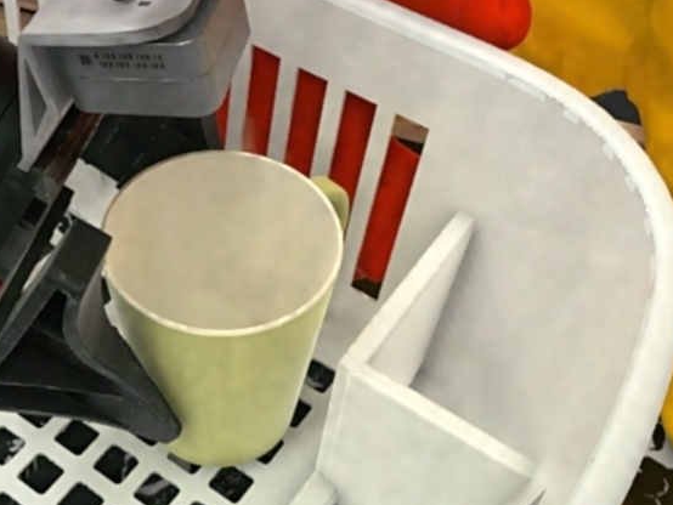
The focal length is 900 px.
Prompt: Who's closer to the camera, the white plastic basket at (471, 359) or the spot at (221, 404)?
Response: The spot at (221, 404)

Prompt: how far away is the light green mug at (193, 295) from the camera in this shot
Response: 38cm

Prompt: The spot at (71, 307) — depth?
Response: 24cm

